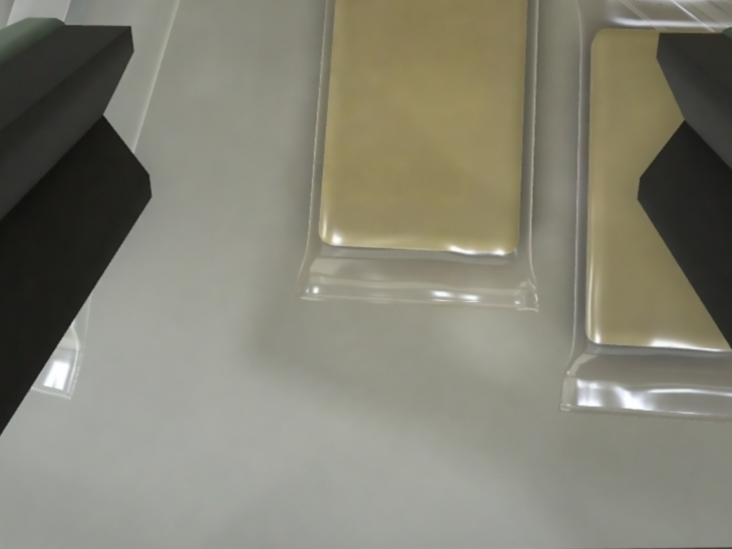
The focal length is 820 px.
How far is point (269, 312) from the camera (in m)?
0.144
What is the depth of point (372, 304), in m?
0.143
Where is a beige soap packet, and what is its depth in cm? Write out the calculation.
Pixel: (406, 181)
Opposite edges: (321, 66), (536, 78)
Apparent size = sqrt((536 - 321)^2 + (78 - 66)^2) = 215 px
Real size: about 3.7 cm
Distance = focal length * real size / apparent size = 820 * 3.7 / 215 = 14.1 cm
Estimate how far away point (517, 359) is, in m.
0.140
